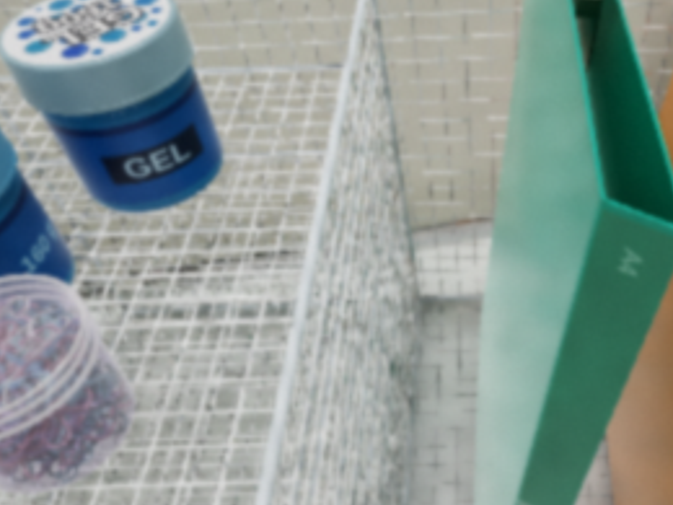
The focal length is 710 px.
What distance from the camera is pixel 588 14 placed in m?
0.192

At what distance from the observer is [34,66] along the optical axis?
28.2 cm

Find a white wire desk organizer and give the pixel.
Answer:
[306, 286]

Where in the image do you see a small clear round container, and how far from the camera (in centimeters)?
[58,446], 22.3 centimeters

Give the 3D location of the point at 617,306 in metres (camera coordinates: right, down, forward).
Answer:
(0.060, 0.011, 0.141)

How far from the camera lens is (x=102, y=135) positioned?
30.0cm

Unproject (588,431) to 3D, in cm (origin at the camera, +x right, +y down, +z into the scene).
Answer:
(6.6, 4.6, 17.2)

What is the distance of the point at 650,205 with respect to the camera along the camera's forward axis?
143mm

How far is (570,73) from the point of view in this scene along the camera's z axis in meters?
0.173

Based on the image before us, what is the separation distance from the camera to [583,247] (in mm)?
141

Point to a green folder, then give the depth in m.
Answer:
(578, 81), 0.161 m

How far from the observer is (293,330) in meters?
0.197

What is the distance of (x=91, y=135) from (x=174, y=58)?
4.4 centimetres

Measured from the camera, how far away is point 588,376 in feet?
0.524

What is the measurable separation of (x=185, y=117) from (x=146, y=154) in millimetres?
21
